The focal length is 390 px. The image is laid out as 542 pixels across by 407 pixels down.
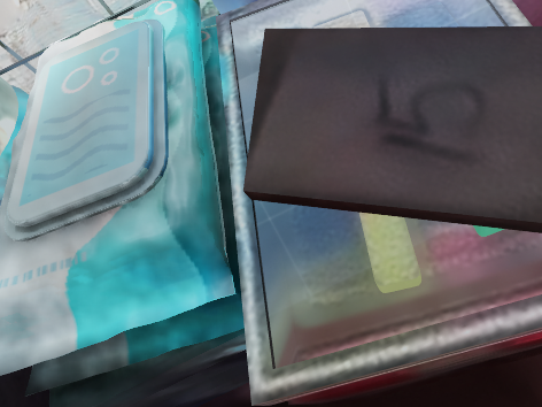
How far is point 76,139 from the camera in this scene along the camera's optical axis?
158mm

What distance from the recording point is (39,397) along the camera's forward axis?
194 millimetres

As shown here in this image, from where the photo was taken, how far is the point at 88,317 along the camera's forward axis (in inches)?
5.41

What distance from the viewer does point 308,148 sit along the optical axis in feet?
0.367

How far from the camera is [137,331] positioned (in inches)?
5.92

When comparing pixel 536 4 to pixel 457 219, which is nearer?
pixel 457 219

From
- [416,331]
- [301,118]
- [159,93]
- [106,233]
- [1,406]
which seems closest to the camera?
[416,331]

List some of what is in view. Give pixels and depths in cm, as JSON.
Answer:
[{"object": "teal wipes pack", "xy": [122, 162], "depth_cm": 14.3}]

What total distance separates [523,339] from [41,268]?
0.146m

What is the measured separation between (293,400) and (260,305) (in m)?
0.032

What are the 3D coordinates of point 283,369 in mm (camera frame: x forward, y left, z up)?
(96, -4, -38)

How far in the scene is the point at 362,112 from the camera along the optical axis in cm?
11.0

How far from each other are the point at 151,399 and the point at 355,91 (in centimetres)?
15.9

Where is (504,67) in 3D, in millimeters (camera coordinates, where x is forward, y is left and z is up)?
(99, -66, 38)

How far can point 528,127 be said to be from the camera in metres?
0.090

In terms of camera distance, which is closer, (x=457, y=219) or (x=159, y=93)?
(x=457, y=219)

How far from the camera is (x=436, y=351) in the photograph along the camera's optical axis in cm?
8.5

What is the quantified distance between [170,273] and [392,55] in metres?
0.096
